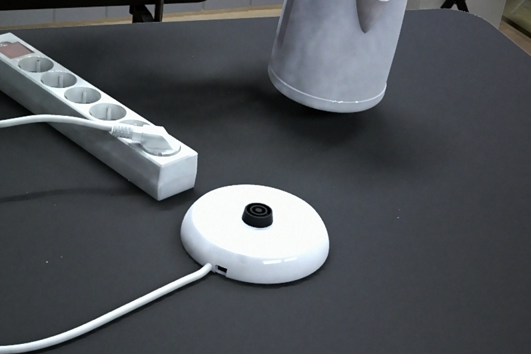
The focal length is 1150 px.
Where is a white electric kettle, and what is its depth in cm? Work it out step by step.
Location: (347, 61)
Opposite edges: (281, 10), (398, 39)
Size in pixels = sqrt((398 - 281)**2 + (39 - 10)**2) = 121 px
Actual size ~ 12.8 cm
Distance = focal length * actual size / size in pixels = 1150 * 12.8 / 121 = 121.7 cm
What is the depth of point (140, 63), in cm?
136.5
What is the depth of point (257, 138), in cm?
123.7
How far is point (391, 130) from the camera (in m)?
1.280
